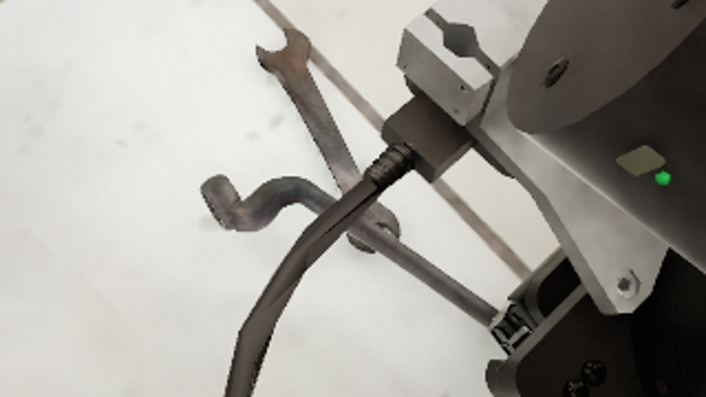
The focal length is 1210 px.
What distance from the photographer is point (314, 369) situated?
1.432 ft

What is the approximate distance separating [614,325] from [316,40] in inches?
11.69

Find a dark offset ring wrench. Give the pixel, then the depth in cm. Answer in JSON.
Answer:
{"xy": [305, 195], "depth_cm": 41.4}

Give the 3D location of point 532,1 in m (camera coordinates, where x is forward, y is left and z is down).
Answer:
(0.272, -0.040, -0.044)

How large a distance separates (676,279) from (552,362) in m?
0.031

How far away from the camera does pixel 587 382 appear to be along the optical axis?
26.1cm

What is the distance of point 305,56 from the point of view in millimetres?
525

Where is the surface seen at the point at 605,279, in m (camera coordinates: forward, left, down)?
(0.256, -0.053, 0.017)

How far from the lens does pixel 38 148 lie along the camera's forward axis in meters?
0.513

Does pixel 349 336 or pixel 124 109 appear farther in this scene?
pixel 124 109

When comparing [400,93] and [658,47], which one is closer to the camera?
[658,47]

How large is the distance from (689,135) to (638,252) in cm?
10.3

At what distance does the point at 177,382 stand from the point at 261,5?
0.641 feet

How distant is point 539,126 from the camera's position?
17.4 centimetres

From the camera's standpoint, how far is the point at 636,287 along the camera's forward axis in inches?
10.24

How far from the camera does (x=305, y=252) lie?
0.841 feet

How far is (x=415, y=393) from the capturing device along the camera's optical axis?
427 mm

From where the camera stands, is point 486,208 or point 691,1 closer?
point 691,1

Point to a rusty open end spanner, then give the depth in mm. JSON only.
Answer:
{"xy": [332, 144], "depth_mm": 493}
